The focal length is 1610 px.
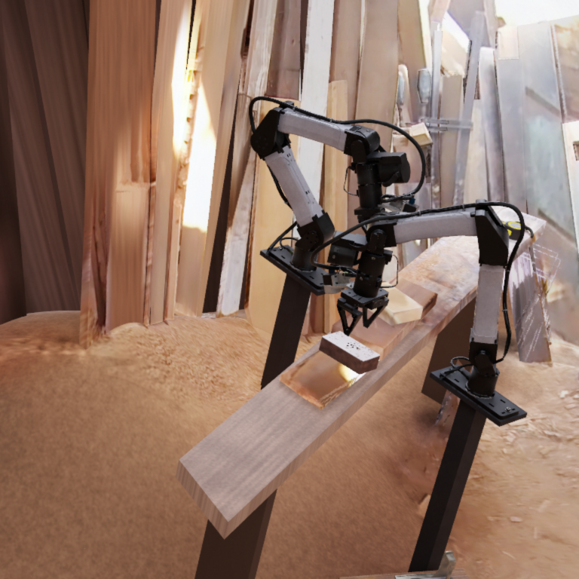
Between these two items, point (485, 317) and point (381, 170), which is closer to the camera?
point (485, 317)

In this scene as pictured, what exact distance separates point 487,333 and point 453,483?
406mm

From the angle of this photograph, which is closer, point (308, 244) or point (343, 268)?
point (343, 268)

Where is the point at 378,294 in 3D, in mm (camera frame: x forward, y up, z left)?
(3622, -11, -199)

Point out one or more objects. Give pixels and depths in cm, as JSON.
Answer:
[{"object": "orange brown plank", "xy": [318, 390], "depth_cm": 355.0}, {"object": "white speckled block", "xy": [353, 350], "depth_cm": 366.4}]

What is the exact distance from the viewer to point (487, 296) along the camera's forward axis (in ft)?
11.68

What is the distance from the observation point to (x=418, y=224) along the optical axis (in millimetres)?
3508

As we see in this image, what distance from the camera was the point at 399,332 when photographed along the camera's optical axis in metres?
3.81

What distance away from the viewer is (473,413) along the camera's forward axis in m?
3.69

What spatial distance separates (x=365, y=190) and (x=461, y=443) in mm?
648

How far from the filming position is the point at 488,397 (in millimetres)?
3668

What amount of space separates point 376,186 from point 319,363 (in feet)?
1.60

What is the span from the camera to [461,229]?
349.7 centimetres

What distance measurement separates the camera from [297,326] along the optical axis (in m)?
4.14

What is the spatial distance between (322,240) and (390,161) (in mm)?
279

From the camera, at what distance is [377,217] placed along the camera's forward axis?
349.2 centimetres

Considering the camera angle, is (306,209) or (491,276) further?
(306,209)

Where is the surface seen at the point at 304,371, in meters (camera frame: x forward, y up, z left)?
(3.607, -0.183, -0.033)
